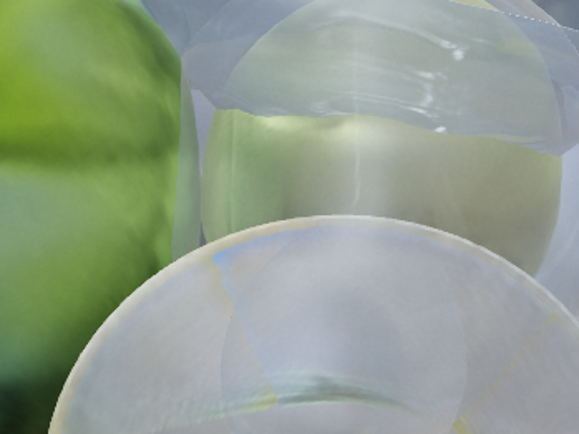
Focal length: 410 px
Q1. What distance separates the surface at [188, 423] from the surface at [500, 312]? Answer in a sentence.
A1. As the crow flies, the surface at [188, 423] to the surface at [500, 312] is 7.0 centimeters.

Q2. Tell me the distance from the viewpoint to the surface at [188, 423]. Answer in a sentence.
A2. From the viewpoint of this photo, the surface at [188, 423] is 8.3 centimeters away.

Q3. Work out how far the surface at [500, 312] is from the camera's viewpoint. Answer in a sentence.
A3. The camera sees the surface at [500, 312] at a depth of 6.6 centimeters.

